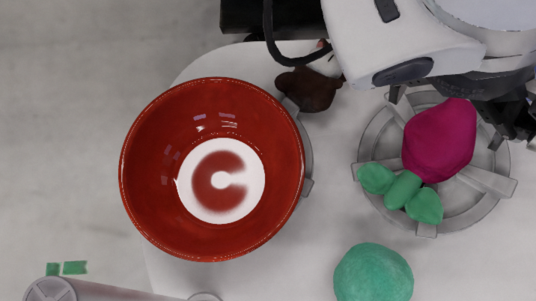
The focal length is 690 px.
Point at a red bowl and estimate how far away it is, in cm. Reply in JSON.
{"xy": [222, 158], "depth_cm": 63.2}
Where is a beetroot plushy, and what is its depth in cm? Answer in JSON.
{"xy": [448, 145], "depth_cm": 56.5}
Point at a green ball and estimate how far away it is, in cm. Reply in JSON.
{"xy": [390, 282], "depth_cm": 55.0}
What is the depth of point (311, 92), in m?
0.621
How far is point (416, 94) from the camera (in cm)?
62.8
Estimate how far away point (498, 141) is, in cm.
49.8
